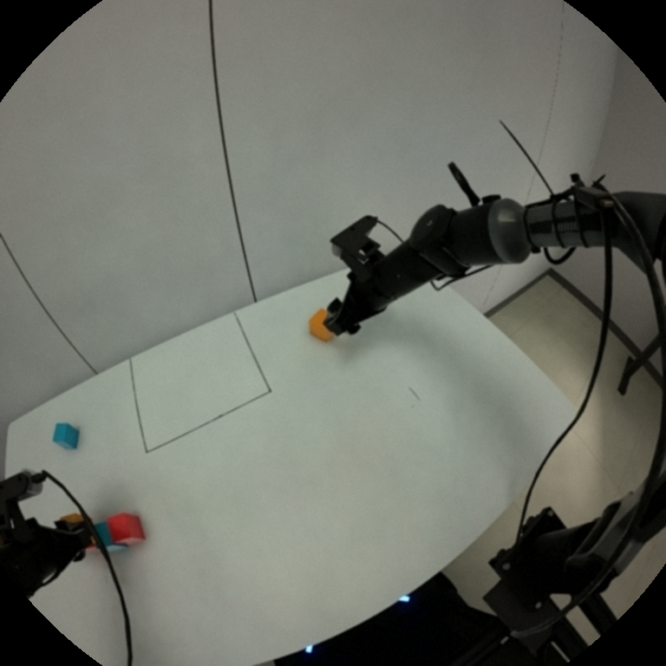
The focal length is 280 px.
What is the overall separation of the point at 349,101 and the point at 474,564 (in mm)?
1474

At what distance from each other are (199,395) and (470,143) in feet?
2.891

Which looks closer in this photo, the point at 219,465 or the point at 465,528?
the point at 465,528

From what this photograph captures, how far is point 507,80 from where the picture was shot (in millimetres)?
449

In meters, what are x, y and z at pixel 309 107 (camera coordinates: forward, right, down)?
(0.356, -0.040, -0.375)

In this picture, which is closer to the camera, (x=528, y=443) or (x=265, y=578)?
(x=265, y=578)

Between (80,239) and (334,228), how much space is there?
0.491 metres

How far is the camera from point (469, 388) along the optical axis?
448 mm

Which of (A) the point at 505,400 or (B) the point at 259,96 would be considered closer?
(B) the point at 259,96

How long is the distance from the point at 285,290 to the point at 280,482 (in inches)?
16.01

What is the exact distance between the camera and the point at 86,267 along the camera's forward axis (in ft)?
1.065

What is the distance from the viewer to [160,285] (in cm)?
43.7

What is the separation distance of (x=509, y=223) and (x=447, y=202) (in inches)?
24.73

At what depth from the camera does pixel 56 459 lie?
31.5cm

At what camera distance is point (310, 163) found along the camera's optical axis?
43.7 cm

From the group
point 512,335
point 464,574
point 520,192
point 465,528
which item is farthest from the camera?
point 512,335

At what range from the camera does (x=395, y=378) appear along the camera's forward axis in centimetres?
46.6

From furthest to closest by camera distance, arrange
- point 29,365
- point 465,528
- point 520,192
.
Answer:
point 520,192
point 29,365
point 465,528

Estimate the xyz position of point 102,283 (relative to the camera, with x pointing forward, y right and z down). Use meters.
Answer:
(0.361, -0.396, -0.086)

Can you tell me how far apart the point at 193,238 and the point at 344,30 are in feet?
1.486

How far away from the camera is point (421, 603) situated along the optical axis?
542mm

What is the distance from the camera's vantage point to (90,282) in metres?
0.344

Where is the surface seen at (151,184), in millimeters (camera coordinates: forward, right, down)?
(315, -273, -224)
